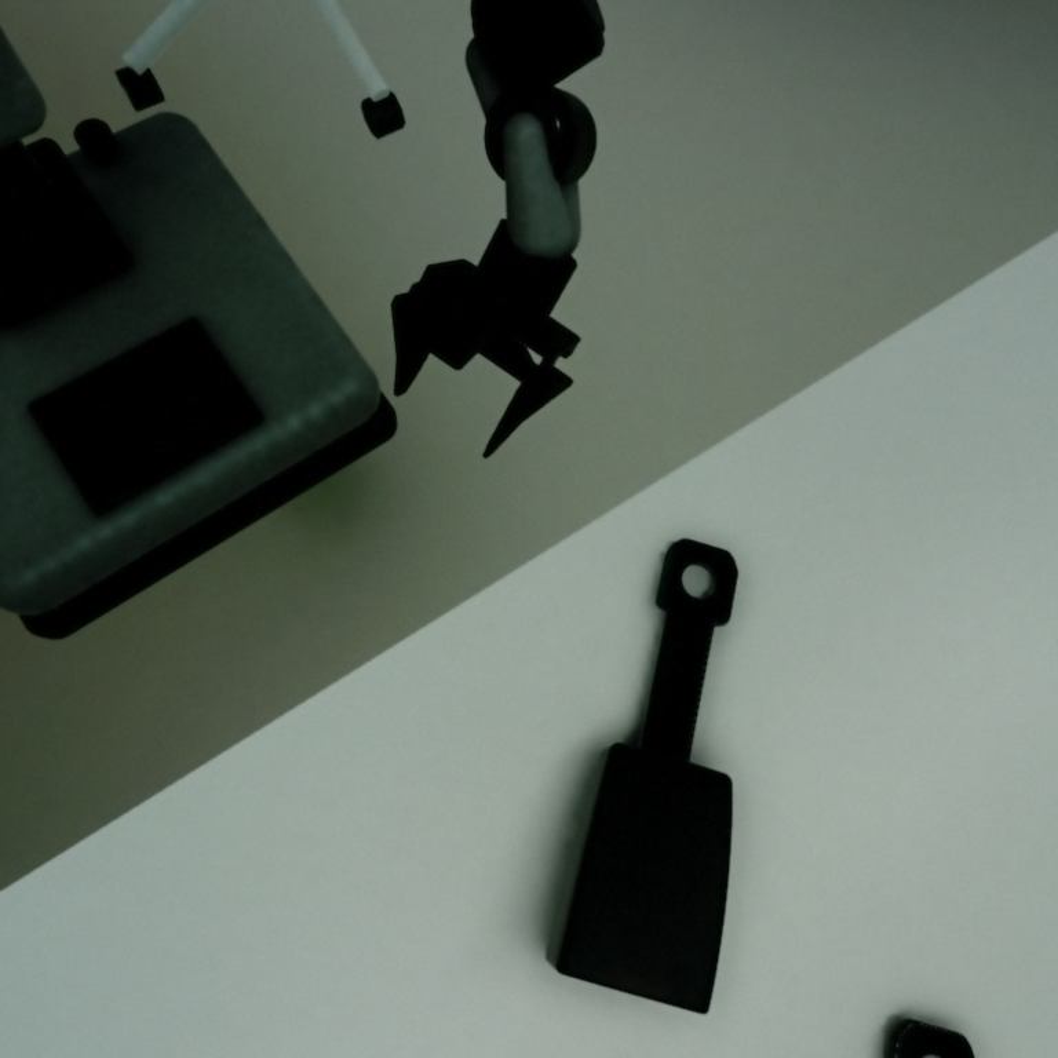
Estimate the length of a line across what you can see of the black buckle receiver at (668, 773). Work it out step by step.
Real size ≈ 15.5 cm
Edges: (624, 992), (714, 547)
Size in pixels = √((714 − 624)² + (992 − 547)²) = 454 px
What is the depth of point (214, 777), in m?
0.275
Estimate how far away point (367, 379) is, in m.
0.916
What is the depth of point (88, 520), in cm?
83.1
